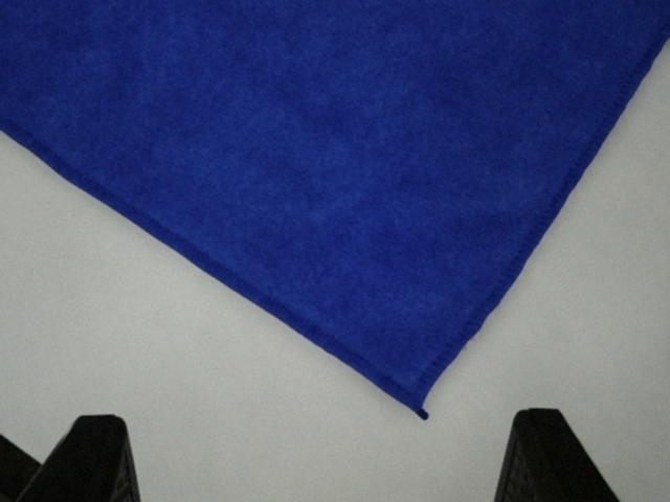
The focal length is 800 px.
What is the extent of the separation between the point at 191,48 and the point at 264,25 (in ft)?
0.111

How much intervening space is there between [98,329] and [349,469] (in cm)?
11.5

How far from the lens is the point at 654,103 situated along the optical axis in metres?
0.347

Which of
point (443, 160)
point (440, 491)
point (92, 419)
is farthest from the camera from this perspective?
point (443, 160)

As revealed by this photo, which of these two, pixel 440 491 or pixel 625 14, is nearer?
pixel 440 491

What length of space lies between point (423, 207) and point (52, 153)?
158mm

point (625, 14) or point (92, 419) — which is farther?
point (625, 14)

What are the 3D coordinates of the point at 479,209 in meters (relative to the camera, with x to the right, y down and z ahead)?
(0.060, -0.017, 0.332)

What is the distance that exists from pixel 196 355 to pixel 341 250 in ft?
0.237

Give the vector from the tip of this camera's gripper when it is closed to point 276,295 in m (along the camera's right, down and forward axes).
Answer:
(-0.021, -0.009, 0.221)

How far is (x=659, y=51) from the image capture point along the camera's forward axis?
35.0cm

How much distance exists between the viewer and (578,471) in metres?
0.085

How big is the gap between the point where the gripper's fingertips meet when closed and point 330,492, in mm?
217

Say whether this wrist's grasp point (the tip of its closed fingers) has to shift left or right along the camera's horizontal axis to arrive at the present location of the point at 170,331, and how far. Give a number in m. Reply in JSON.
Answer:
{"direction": "left", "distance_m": 0.064}

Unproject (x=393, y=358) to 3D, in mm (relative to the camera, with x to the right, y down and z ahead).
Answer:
(23, 42, 317)

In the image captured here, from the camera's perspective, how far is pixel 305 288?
324 millimetres

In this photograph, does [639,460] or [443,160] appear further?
[443,160]

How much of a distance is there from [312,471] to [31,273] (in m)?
0.140

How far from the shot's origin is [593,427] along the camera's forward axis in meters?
0.314

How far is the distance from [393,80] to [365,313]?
0.338ft

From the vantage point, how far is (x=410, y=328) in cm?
32.0

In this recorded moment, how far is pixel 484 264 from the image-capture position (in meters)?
0.327

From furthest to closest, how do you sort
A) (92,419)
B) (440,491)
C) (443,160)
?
(443,160)
(440,491)
(92,419)

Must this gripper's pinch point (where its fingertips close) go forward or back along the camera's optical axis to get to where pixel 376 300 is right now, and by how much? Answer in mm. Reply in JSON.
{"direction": "forward", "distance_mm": 221}

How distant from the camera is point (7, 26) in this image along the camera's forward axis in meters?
0.353

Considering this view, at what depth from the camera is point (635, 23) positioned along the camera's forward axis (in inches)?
13.89

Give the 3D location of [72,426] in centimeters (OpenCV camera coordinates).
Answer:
(-3.1, 2.1, 9.5)
